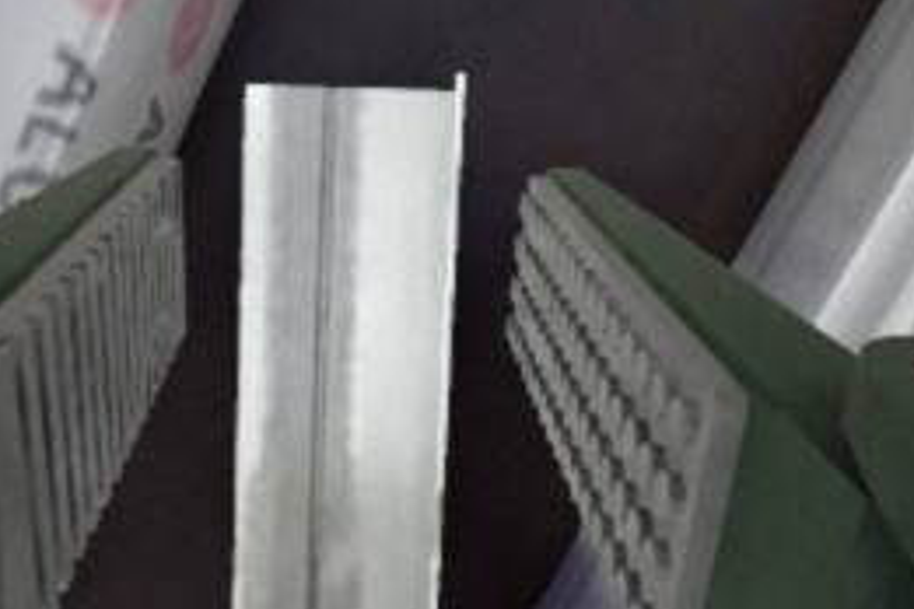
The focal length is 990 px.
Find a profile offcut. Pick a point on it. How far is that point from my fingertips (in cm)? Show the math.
Where the fingertips would meet: at (349, 255), depth ≈ 12.2 cm
Profile offcut: at (376, 463), depth ≈ 14.3 cm
Ahead = object depth - fingertip depth = 14.3 - 12.2 = 2.1 cm
Right of the fingertips ≈ 0.3 cm
Down from the fingertips ≈ 2.7 cm
Distance = √(ahead² + right² + down²) = √(2.1² + 0.3² + 2.7²) = 3.4 cm
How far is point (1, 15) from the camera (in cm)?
13.3
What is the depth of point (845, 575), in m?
0.046
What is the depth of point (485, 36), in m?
0.180
